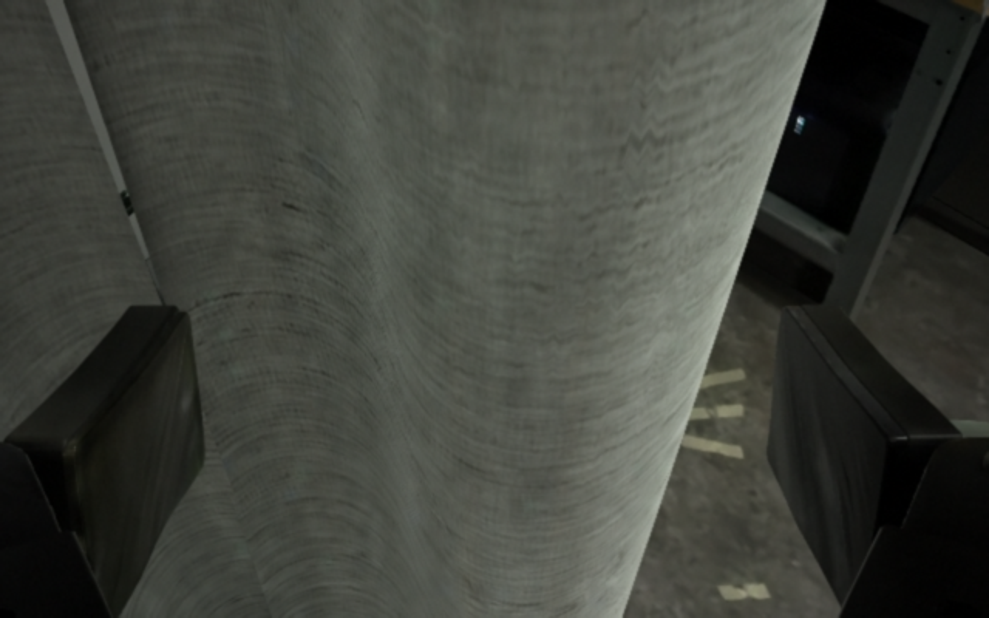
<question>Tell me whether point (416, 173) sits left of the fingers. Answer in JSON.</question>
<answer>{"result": true}</answer>
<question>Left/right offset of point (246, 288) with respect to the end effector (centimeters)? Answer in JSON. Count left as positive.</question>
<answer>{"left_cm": 6.1}</answer>
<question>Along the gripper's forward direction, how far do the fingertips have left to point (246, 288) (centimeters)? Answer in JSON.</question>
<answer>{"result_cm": 11.8}</answer>
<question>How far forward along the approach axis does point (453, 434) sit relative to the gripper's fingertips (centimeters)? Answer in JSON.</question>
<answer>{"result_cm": 5.9}</answer>
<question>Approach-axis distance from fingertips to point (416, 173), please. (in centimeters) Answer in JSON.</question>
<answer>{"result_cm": 2.5}</answer>
